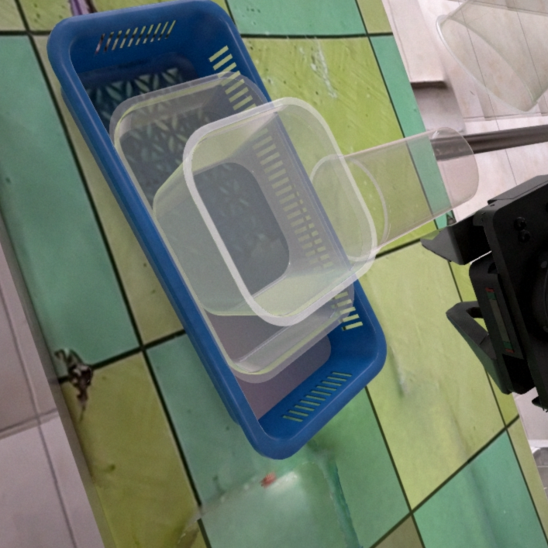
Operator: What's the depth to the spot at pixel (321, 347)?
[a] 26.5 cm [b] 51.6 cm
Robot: [b]
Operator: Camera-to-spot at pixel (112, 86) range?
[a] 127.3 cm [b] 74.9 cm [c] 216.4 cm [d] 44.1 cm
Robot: [d]
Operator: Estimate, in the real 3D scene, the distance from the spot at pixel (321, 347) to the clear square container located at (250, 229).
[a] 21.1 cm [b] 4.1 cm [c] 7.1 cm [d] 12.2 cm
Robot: [d]
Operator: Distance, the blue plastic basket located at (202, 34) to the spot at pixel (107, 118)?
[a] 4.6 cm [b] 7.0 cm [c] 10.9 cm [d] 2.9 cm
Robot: [c]
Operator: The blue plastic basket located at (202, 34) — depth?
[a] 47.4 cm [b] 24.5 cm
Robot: [a]
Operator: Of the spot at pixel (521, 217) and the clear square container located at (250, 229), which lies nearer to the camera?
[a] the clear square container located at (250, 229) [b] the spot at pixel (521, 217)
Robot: [b]
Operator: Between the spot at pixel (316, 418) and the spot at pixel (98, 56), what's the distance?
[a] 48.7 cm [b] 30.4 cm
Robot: [b]
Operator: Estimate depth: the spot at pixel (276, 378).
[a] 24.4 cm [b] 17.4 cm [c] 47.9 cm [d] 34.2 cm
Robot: [c]
